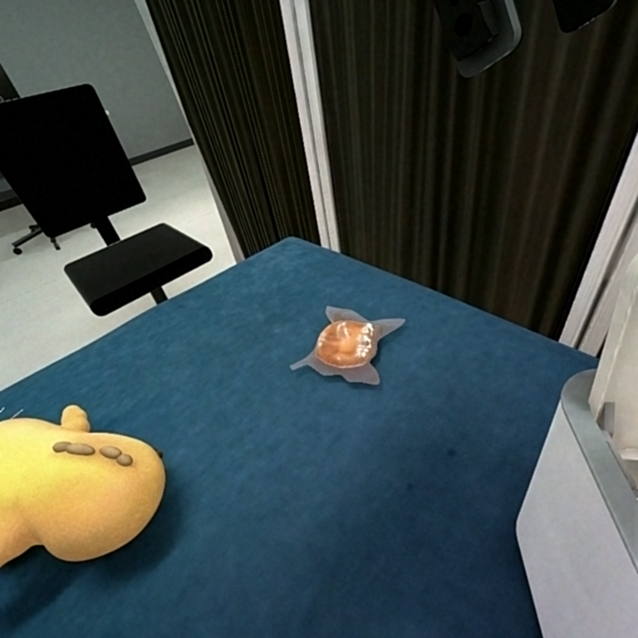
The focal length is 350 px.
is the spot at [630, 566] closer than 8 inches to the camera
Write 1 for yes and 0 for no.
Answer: 1
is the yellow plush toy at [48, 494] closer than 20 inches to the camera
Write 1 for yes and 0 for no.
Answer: 1
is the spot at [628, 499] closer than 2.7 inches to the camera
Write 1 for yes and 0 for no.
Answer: 0
